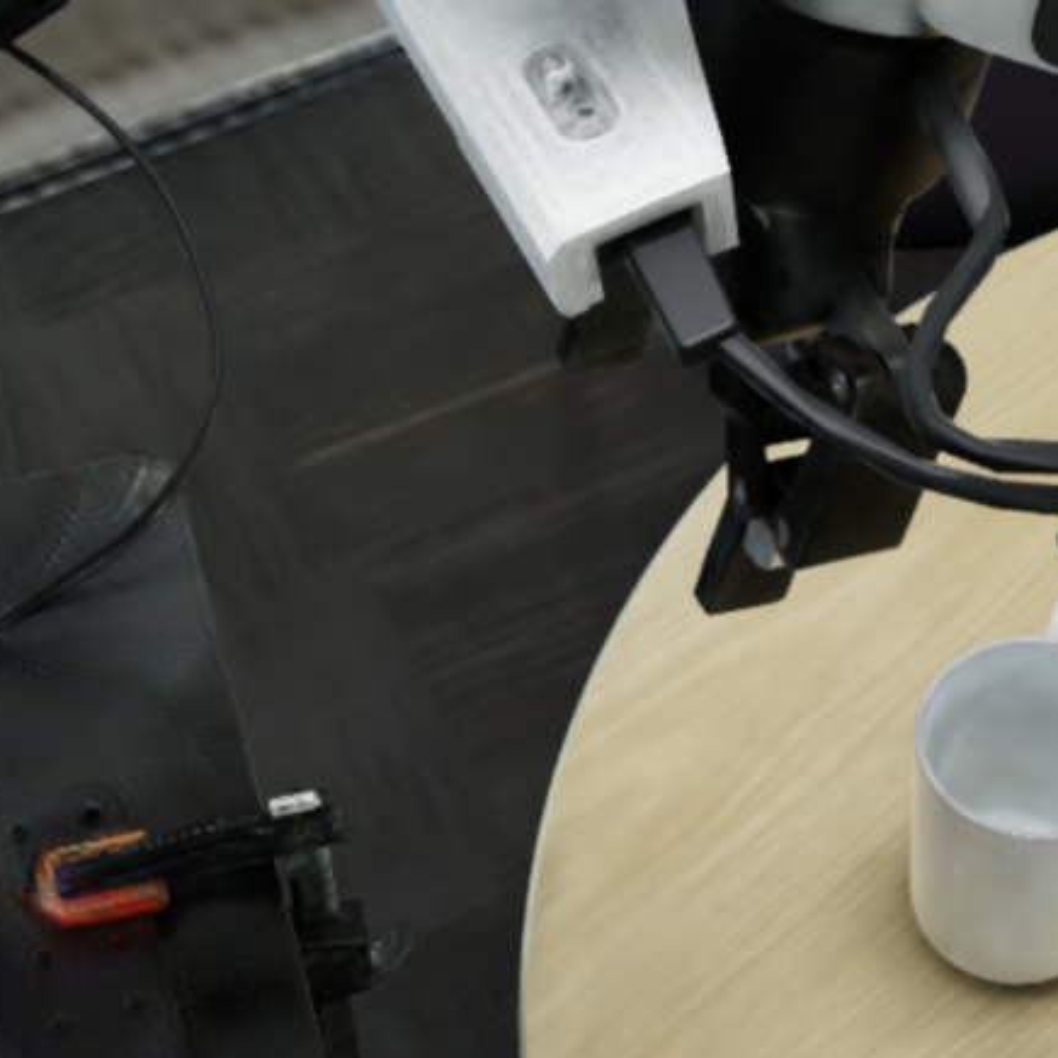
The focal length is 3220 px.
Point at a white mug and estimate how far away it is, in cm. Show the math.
Position in the image: (1030, 743)
Opposite edges: (1031, 982), (1038, 635)
Apparent size = √((1038 - 1031)² + (982 - 635)²) = 347 px
Physical size ≈ 13.7 cm
Distance from the camera = focal length × physical size / apparent size = 3220 × 13.7 / 347 = 127.1 cm
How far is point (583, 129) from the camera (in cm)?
58.5
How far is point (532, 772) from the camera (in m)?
2.177
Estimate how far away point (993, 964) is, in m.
1.235
